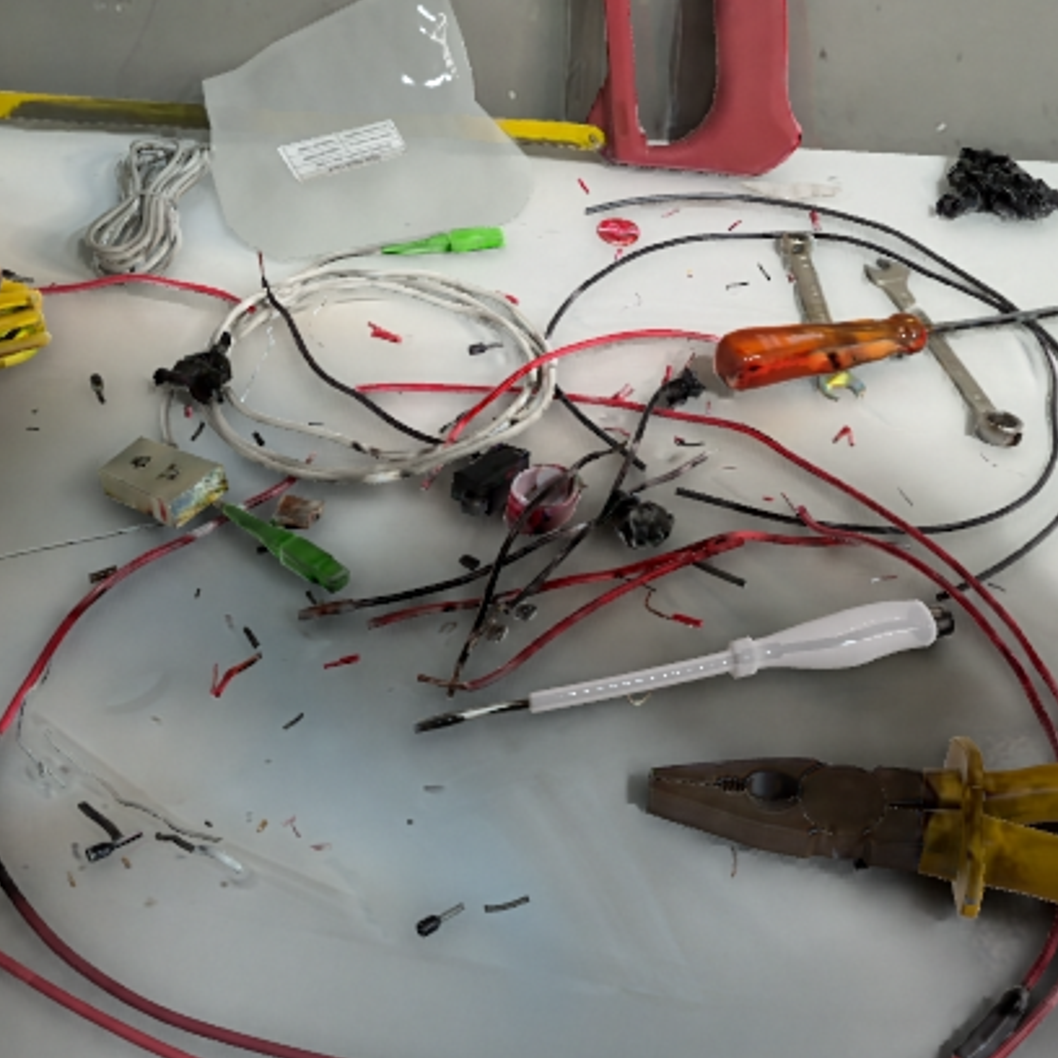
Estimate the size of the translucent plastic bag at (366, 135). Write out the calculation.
Real size ≈ 14.4 cm
Endpoints: (220, 201), (474, 87)
Size in pixels = √((474 - 220)² + (201 - 87)²) = 278 px
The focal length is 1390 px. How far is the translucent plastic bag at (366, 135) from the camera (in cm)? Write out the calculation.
Depth = focal length × real size / size in pixels = 1390 × 14.4 / 278 = 72.0 cm
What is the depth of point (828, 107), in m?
0.754
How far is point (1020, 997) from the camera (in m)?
0.380
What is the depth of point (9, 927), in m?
0.376
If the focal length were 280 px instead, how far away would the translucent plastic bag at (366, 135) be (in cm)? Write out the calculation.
Depth = focal length × real size / size in pixels = 280 × 14.4 / 278 = 14.5 cm
